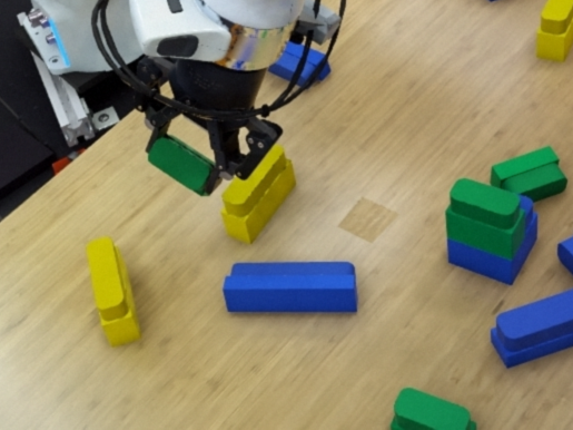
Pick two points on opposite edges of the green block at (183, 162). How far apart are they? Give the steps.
Physical size ≈ 6.1 cm
Opposite edges: (154, 143), (207, 179)
Size in pixels = √((207 − 154)² + (179 − 143)²) = 64 px
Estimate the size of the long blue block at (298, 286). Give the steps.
Physical size ≈ 12.8 cm
Opposite edges: (223, 286), (355, 286)
Size in pixels = 355 − 223 = 132 px
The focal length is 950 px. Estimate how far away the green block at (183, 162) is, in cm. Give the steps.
Distance from the camera = focal length × physical size ÷ size in pixels = 950 × 6.1 ÷ 64 = 90.5 cm
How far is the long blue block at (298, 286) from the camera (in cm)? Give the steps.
Distance from the camera = focal length × physical size ÷ size in pixels = 950 × 12.8 ÷ 132 = 92.1 cm
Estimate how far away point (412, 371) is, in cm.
86.0
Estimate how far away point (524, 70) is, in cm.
110.7
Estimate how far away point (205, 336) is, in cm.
94.0
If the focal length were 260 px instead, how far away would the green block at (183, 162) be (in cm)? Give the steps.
Distance from the camera = focal length × physical size ÷ size in pixels = 260 × 6.1 ÷ 64 = 24.8 cm
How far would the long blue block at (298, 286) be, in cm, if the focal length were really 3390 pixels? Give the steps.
Distance from the camera = focal length × physical size ÷ size in pixels = 3390 × 12.8 ÷ 132 = 328.7 cm
